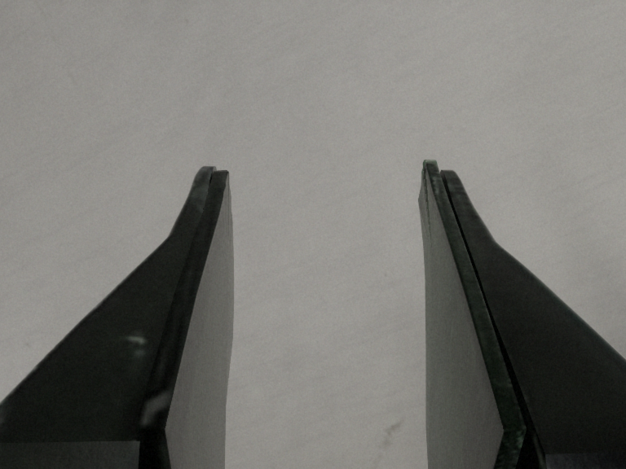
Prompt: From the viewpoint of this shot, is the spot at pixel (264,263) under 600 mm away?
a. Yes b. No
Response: a. Yes

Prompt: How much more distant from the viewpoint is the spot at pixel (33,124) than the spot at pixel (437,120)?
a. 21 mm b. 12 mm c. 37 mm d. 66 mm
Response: d. 66 mm

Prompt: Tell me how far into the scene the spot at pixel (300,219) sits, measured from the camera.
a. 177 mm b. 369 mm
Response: b. 369 mm

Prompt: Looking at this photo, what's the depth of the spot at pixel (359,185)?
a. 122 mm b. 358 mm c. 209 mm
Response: b. 358 mm

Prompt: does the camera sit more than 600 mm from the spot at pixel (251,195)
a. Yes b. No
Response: b. No

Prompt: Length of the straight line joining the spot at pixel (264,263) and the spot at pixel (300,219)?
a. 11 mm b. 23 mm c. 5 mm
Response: b. 23 mm

